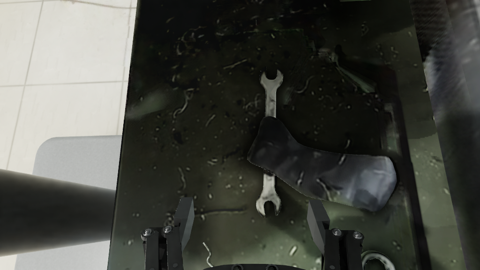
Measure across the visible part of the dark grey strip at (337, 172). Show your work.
Actual size ≈ 13.0 cm
Edges: (252, 143), (392, 192)
Size in the image = sqrt((392 - 252)^2 + (192 - 143)^2) = 148 px
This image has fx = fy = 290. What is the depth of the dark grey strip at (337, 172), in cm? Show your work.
Distance from the camera = focal length * actual size / size in the image = 290 * 13.0 / 148 = 25.5 cm
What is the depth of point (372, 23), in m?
0.31
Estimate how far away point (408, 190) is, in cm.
26.2
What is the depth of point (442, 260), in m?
0.24
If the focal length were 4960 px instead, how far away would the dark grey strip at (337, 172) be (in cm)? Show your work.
Distance from the camera = focal length * actual size / size in the image = 4960 * 13.0 / 148 = 435.7 cm
